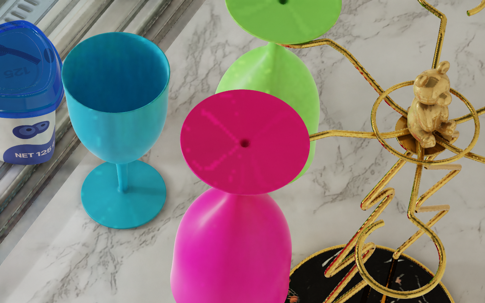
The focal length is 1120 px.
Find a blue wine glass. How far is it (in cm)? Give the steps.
Pixel: (97, 85)
Opposite edges: (74, 130), (162, 130)
Span in pixels = 162 - 74 = 88 px
Physical span: about 6.9 cm
Distance = focal length * physical span / span in pixels = 1120 * 6.9 / 88 = 87.8 cm
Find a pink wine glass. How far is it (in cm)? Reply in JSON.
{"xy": [219, 135], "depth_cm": 65.4}
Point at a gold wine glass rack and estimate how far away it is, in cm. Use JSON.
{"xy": [428, 114], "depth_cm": 66.5}
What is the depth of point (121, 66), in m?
0.915
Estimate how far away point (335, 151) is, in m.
1.035
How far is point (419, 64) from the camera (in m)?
1.105
